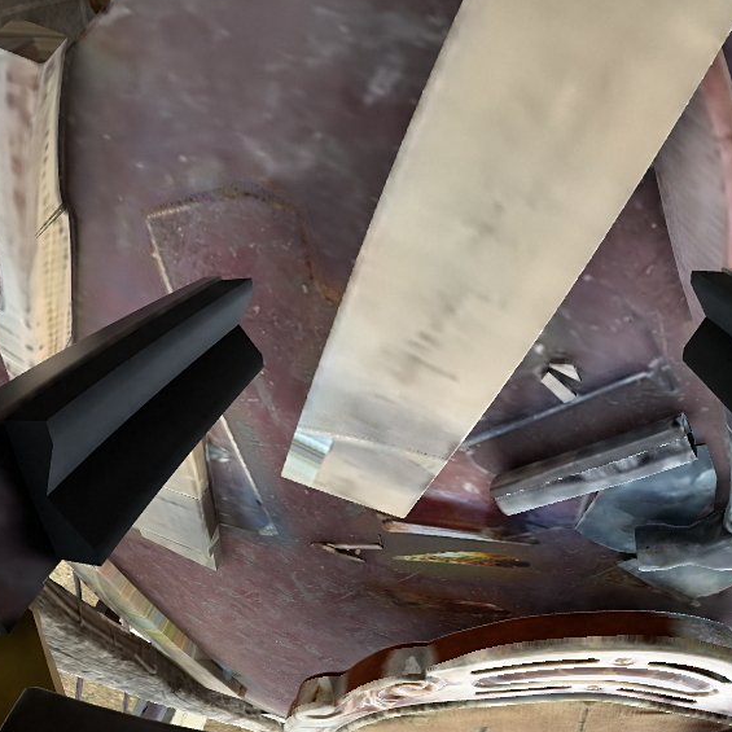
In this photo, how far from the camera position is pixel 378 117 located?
0.685ft

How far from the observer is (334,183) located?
0.765ft

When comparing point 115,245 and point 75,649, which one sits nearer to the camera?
point 115,245

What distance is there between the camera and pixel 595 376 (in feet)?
0.820

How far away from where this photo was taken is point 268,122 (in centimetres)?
22.5

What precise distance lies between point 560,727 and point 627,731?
58 millimetres

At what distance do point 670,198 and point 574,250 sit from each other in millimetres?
42

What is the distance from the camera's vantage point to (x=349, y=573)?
441 mm

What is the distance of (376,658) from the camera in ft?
1.167

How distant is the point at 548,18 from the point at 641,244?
0.363 ft

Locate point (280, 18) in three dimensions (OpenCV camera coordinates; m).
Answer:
(-0.039, -0.138, 0.194)

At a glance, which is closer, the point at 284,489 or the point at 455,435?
the point at 455,435

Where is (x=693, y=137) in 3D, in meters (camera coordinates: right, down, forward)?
(0.101, -0.074, 0.145)

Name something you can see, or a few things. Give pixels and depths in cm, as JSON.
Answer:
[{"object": "grey half-round strip", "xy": [654, 450], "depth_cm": 23.6}, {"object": "pale wooden slat", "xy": [428, 288], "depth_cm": 19.2}]

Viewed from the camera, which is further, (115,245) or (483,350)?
(115,245)

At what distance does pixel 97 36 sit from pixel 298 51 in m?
0.111

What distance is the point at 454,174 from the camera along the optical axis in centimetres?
16.3

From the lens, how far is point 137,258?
0.298 meters
